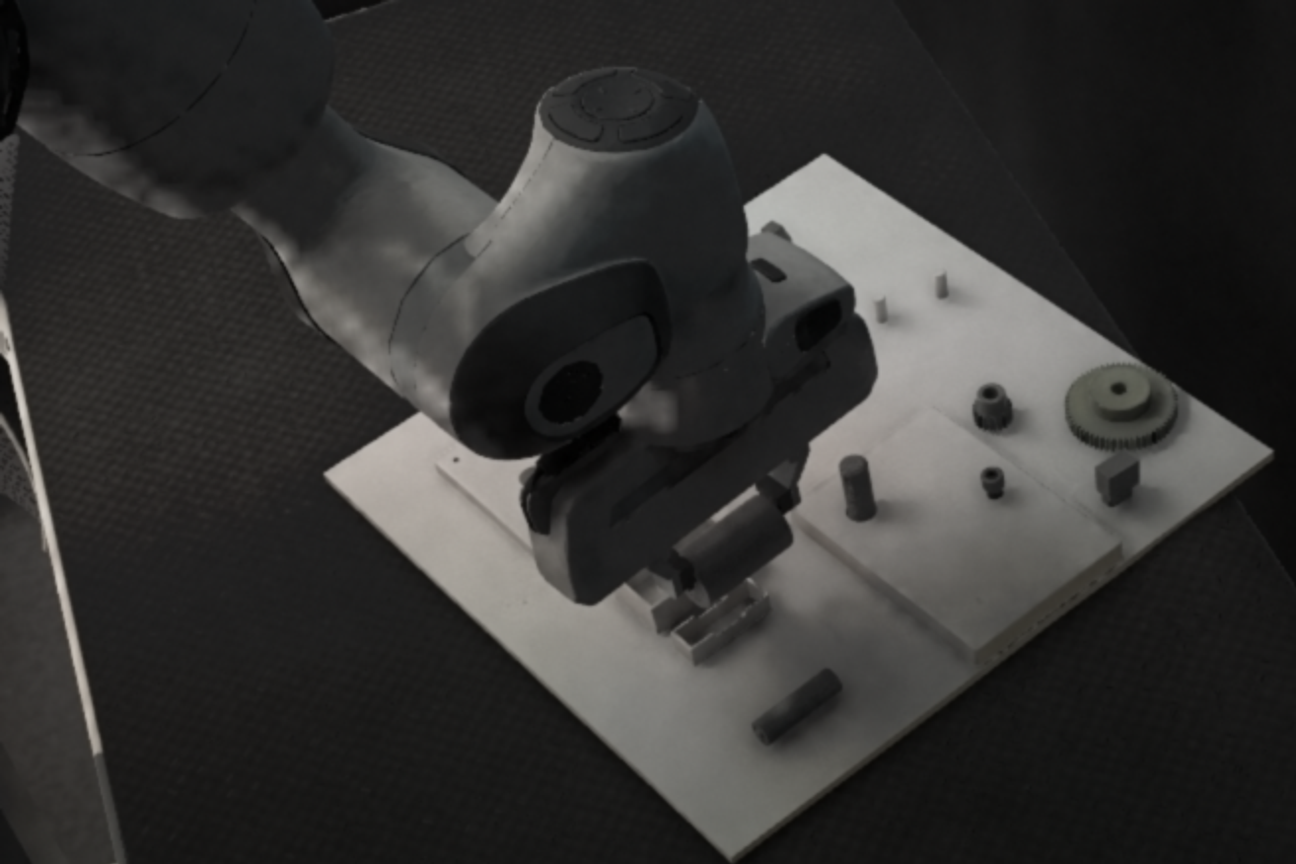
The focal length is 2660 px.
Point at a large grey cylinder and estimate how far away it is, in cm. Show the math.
Location: (734, 543)
Opposite edges: (696, 577), (782, 512)
Apparent size = sqrt((782 - 696)^2 + (577 - 512)^2) = 108 px
True size ≈ 5.8 cm
Distance from the camera = focal length * true size / apparent size = 2660 * 5.8 / 108 = 142.9 cm
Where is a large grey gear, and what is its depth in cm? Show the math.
Location: (1149, 411)
Opposite edges: (1065, 408), (1177, 408)
Apparent size = 1177 - 1065 = 112 px
True size ≈ 6.2 cm
Distance from the camera = focal length * true size / apparent size = 2660 * 6.2 / 112 = 147.2 cm
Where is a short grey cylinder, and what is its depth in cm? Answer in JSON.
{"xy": [861, 476], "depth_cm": 141.2}
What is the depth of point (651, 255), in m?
1.159
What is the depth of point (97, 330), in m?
1.670
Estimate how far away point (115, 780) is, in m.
1.409
